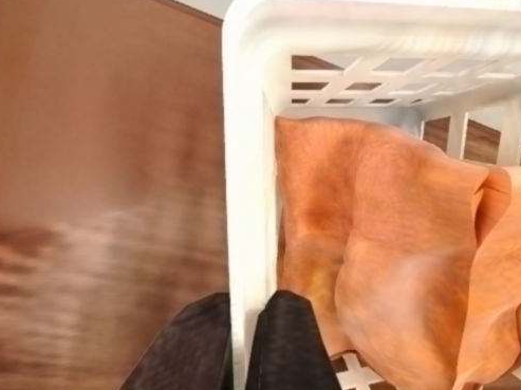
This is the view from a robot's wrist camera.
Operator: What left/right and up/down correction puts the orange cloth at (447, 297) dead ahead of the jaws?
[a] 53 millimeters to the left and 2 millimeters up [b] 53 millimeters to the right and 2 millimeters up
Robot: b
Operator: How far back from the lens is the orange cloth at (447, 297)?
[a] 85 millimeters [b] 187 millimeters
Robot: a
